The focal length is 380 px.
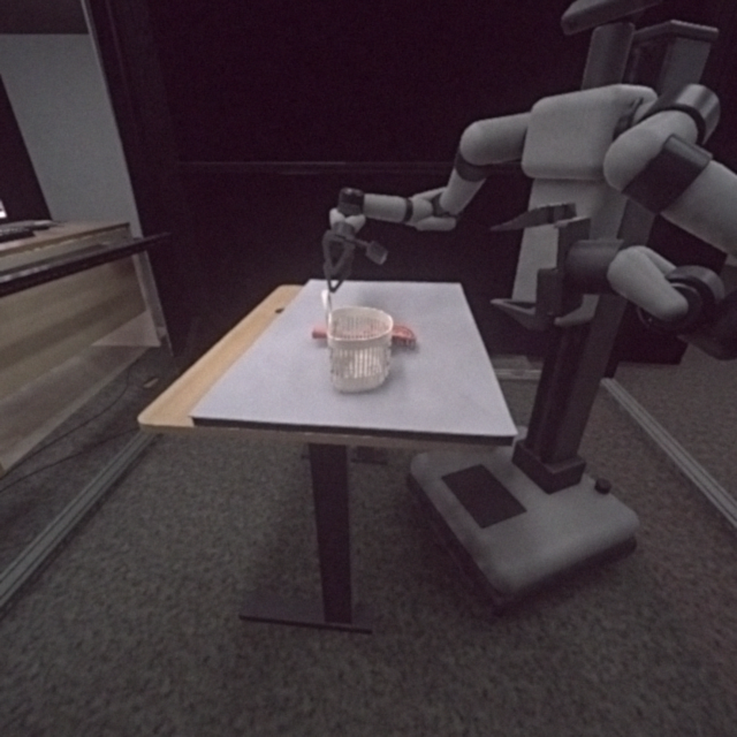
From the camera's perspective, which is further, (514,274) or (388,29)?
(514,274)

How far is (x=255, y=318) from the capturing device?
41.00 inches

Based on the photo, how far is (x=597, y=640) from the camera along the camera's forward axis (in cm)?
93.7

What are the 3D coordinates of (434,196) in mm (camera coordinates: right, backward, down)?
(183, -1063, -476)

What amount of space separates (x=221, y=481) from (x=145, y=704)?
658 millimetres

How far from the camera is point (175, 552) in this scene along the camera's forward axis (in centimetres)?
115.0

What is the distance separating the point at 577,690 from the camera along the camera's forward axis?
2.784ft

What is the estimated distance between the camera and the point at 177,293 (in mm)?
2113

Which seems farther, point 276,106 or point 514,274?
point 514,274

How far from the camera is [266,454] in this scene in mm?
1540

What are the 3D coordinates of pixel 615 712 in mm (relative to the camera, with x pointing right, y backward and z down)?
(524, -815, 729)

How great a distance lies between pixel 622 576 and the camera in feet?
3.556

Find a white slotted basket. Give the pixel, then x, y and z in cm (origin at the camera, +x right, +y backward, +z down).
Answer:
(359,380), at (-1.5, -64.5, 2.0)

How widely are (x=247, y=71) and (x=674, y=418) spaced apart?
2483 mm

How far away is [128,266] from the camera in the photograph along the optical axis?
2.159 meters

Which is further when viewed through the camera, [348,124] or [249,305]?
[249,305]

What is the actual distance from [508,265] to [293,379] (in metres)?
1.704

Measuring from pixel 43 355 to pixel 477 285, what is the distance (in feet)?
6.748
